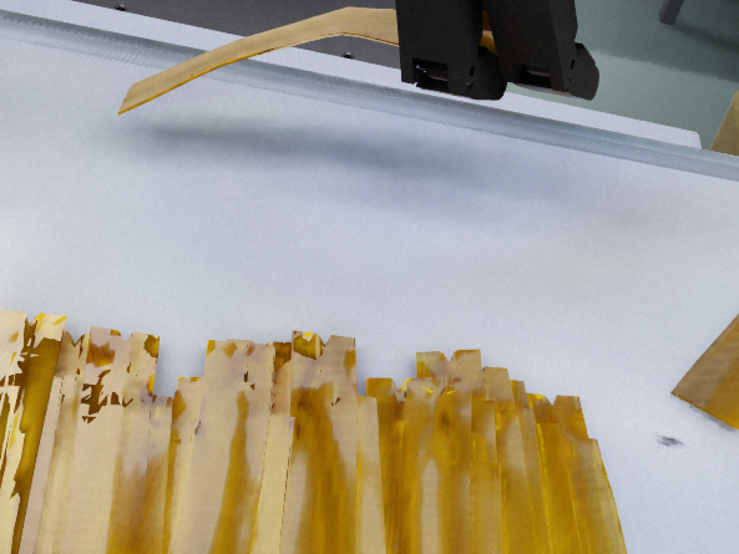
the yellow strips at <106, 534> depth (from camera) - 15.4 in
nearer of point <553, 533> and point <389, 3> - point <553, 533>
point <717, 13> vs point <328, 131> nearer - point <328, 131>
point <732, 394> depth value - 19.6 in
